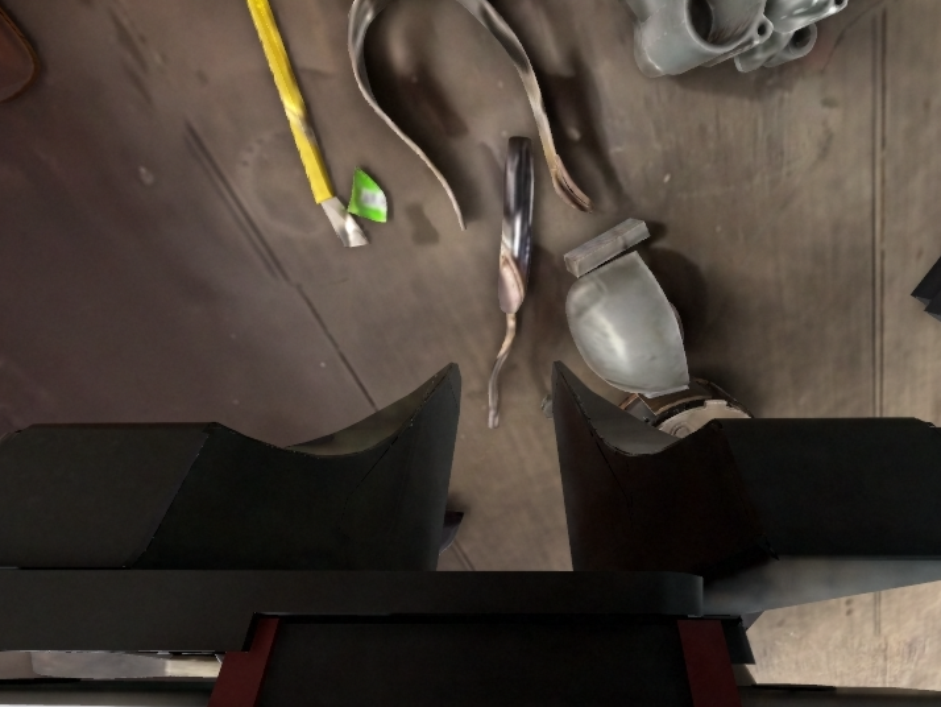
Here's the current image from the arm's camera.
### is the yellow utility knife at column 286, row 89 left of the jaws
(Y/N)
Y

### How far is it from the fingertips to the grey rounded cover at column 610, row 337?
4 inches

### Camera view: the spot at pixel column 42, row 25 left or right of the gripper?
left

